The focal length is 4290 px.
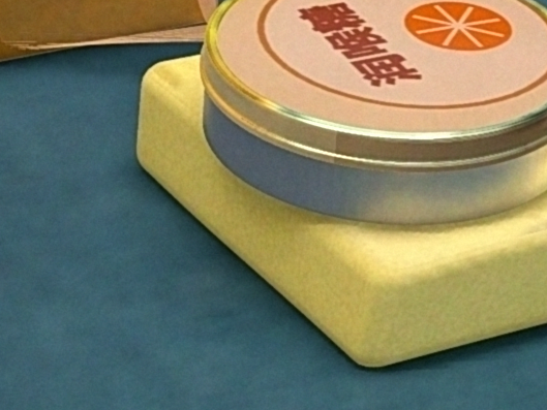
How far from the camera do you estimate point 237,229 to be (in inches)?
34.08

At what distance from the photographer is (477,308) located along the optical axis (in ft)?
2.757

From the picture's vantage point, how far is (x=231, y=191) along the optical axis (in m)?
0.865

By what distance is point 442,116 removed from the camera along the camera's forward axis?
32.94 inches

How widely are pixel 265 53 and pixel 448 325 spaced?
0.067 metres

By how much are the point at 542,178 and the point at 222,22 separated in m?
0.073

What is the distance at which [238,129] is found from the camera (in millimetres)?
846

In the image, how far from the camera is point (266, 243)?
85.7cm

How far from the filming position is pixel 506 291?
0.842m

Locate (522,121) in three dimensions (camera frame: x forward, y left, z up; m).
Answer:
(0.837, -0.049, 0.016)

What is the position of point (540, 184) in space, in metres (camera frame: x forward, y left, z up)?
(0.850, -0.053, 0.004)

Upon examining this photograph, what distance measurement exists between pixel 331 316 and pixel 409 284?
0.067 feet

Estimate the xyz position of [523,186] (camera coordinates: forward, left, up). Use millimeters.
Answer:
(846, -49, 4)

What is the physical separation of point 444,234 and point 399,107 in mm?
26

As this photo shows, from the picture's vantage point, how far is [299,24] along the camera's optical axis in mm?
866

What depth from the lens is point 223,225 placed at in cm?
87.0
